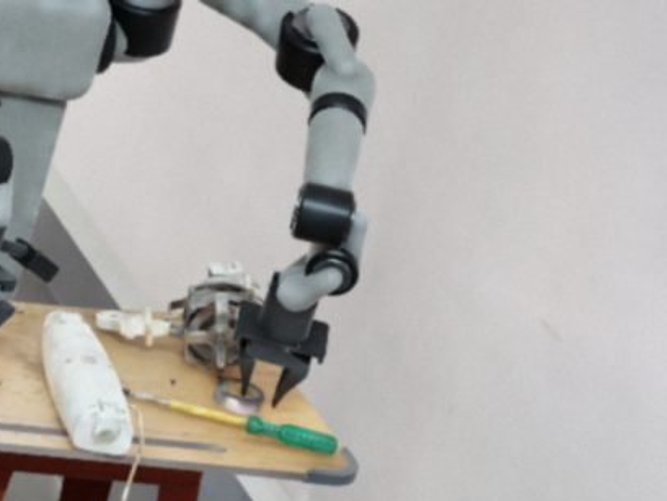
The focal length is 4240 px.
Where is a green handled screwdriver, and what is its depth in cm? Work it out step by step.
Pixel: (312, 438)
Endpoints: (246, 423), (337, 447)
Span in the image = √((337 − 246)² + (447 − 423)²) = 94 px
Physical span ≈ 10.2 cm
Distance = focal length × physical span / span in the image = 4240 × 10.2 / 94 = 460.1 cm
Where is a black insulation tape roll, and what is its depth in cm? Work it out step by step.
Pixel: (256, 397)
Endpoints: (215, 388), (262, 404)
Span in the image = √((262 − 215)² + (404 − 388)²) = 50 px
Physical span ≈ 5.4 cm
Distance = focal length × physical span / span in the image = 4240 × 5.4 / 50 = 457.9 cm
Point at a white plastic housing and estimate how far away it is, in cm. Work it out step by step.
Pixel: (103, 430)
Endpoints: (52, 396), (115, 373)
Span in the image = √((115 − 52)² + (396 − 373)²) = 67 px
Physical span ≈ 7.3 cm
Distance = focal length × physical span / span in the image = 4240 × 7.3 / 67 = 462.0 cm
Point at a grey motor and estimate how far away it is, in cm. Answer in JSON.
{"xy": [222, 281], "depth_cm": 473.9}
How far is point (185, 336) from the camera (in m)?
4.71
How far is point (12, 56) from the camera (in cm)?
479.9
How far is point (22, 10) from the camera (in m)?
4.78
